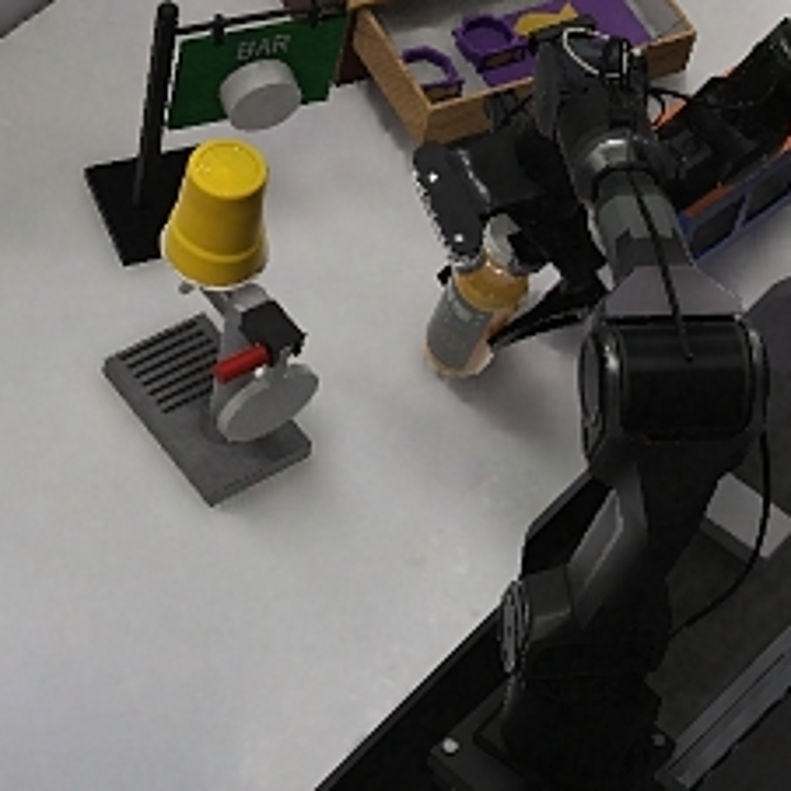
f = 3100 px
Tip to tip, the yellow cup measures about 0.10 meters.
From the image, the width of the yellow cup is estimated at 0.06 meters.
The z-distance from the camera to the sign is 2.20 meters.
